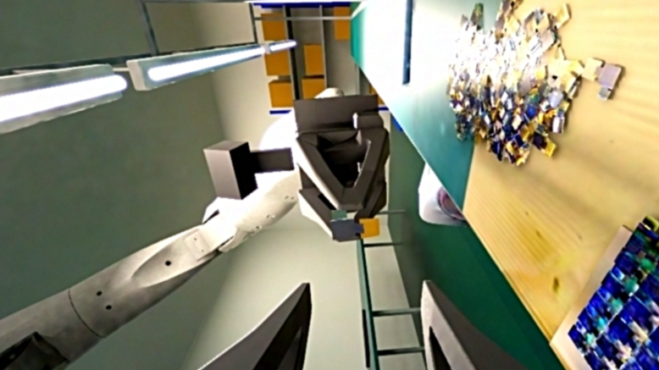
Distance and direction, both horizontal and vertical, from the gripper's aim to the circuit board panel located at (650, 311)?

That's 150 mm right and 43 mm down.

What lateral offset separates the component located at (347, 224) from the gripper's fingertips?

11 mm left, approximately.

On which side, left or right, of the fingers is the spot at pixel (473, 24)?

Easy: right.

